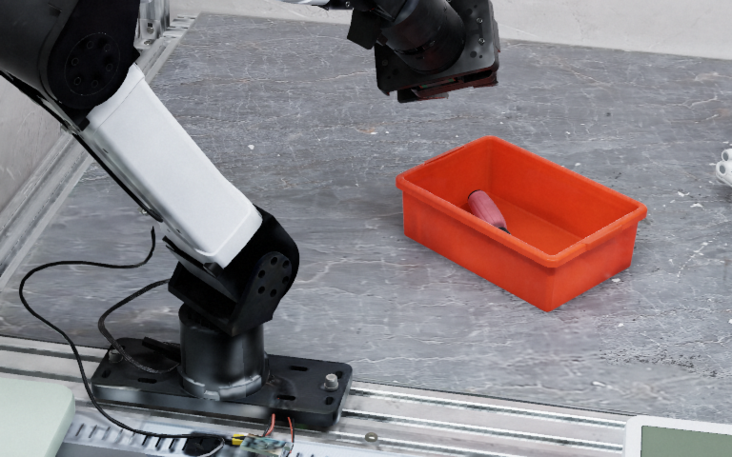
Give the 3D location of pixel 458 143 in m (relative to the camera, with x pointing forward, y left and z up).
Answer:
(1.692, -0.097, 0.089)

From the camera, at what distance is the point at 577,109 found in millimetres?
1762

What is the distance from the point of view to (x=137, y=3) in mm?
1037

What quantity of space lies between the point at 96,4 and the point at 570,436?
514 mm

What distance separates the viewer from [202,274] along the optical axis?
1.231 meters

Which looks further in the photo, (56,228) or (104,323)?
(56,228)

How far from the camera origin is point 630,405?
4.283ft

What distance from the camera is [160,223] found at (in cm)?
118.9

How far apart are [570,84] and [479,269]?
426mm

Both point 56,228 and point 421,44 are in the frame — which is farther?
point 56,228

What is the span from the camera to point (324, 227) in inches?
60.69

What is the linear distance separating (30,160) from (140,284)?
1.078 ft

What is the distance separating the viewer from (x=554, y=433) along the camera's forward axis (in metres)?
1.272

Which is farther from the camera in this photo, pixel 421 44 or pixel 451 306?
pixel 451 306

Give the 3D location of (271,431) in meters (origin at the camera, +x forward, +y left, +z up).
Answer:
(1.253, 0.073, -0.157)

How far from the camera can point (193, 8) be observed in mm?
2018

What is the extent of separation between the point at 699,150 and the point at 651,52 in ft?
0.799
